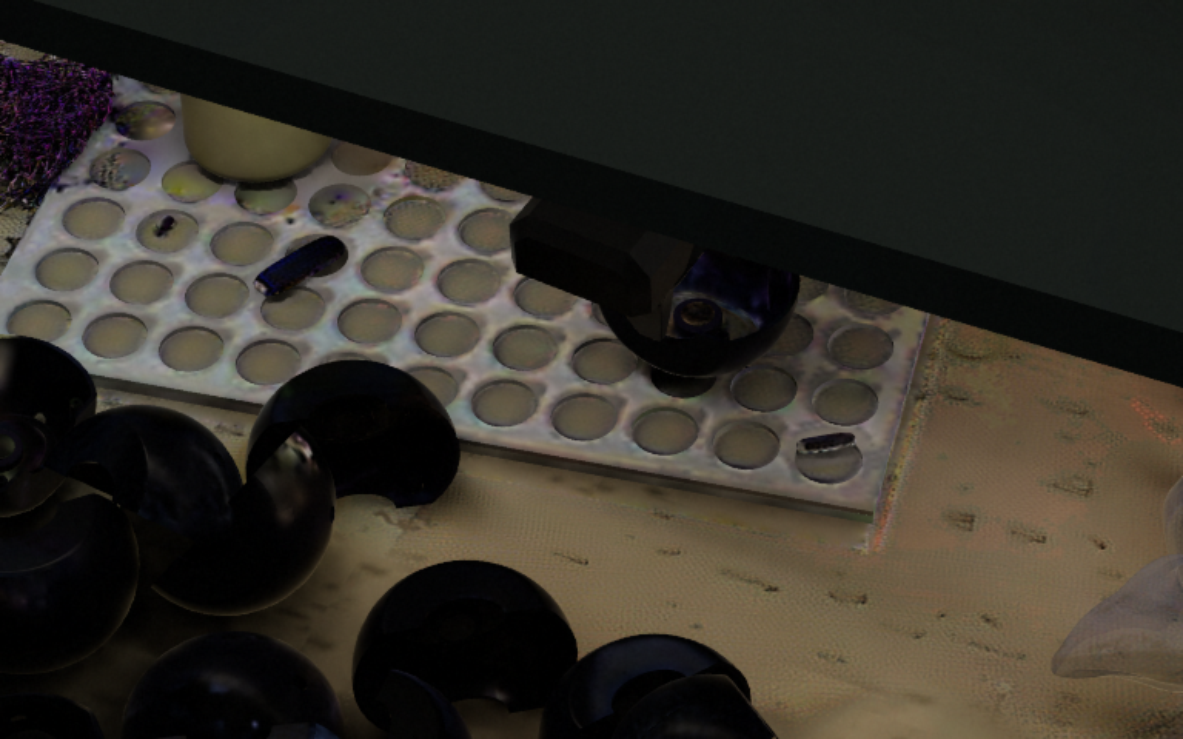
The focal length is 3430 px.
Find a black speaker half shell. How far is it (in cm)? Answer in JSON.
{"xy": [267, 558], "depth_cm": 129.6}
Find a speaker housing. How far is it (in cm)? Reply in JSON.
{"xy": [150, 468], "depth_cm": 130.4}
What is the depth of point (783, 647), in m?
1.33
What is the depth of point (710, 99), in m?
0.88
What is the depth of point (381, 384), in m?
1.35
